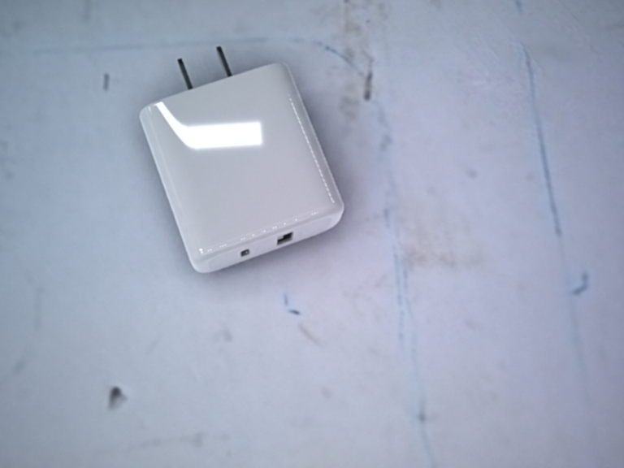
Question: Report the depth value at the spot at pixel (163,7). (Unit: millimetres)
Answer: about 245 millimeters

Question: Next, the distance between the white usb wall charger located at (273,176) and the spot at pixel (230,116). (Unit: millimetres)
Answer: about 22 millimeters

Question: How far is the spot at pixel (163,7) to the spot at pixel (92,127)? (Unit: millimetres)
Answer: about 48 millimeters

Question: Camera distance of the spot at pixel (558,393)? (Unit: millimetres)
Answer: about 225 millimeters

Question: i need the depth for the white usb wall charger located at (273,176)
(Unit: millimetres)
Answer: about 206 millimeters

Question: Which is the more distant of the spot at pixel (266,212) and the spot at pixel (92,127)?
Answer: the spot at pixel (92,127)

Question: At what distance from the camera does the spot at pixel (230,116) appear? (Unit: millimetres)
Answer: about 209 millimeters

